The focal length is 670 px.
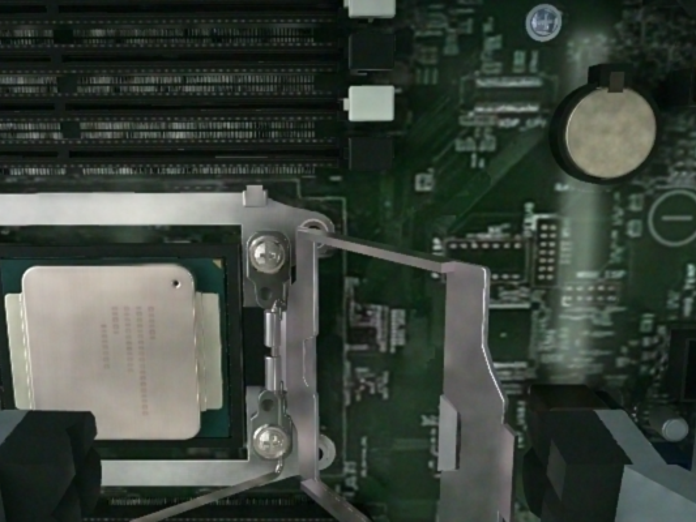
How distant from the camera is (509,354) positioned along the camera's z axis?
0.166m

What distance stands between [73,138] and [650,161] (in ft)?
0.433

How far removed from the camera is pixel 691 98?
148 millimetres

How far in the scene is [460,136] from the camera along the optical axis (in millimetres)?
156

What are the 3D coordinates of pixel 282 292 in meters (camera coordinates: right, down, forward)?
(-0.015, 0.008, 0.157)

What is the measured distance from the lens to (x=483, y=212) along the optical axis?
0.524ft

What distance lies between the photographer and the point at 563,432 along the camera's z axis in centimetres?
10.4

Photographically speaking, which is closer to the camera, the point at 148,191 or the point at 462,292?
the point at 462,292

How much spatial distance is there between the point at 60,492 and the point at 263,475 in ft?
0.240

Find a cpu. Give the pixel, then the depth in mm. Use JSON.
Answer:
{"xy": [107, 329], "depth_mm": 154}

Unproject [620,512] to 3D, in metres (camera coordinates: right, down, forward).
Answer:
(0.040, 0.036, 0.098)

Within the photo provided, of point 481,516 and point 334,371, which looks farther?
point 334,371

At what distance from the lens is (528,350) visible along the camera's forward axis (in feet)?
0.546

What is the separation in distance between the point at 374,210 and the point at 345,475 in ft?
0.225

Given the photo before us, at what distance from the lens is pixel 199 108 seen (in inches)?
5.82

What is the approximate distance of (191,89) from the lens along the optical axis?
152 mm

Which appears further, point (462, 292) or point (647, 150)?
point (647, 150)

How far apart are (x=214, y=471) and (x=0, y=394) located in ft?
0.184
